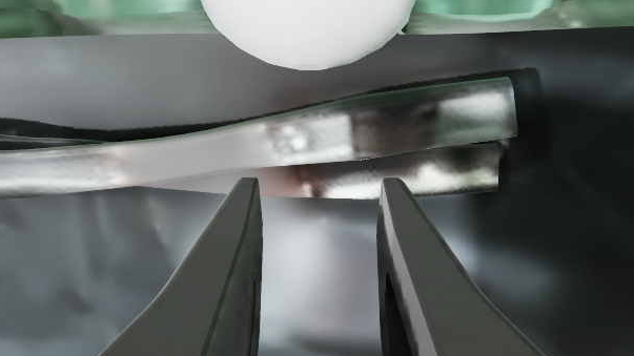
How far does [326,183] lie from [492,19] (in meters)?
0.119

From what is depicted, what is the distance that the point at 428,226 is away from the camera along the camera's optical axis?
0.084 metres

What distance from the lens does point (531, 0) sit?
0.083m

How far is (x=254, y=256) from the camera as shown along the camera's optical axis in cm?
9.6

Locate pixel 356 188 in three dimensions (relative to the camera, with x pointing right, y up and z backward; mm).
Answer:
(13, -3, -201)

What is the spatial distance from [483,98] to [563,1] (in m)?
0.071

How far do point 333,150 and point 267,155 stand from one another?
1.9 cm

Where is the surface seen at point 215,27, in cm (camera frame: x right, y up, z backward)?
(-1.6, 2.3, -9.6)

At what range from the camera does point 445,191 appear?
0.659 feet

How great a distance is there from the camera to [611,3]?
10.4 centimetres

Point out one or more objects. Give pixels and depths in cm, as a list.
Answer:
- metal utensil (325, 149): 17.5 cm

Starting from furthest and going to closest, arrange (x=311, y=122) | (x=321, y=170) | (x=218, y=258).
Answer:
(x=321, y=170) → (x=311, y=122) → (x=218, y=258)

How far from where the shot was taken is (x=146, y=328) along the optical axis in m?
0.065

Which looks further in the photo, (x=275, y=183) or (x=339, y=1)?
(x=275, y=183)

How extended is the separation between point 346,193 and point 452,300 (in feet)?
0.438

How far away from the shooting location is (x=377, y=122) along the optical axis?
17.1 centimetres

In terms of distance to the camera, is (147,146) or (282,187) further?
(282,187)

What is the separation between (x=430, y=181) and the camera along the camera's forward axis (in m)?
0.200
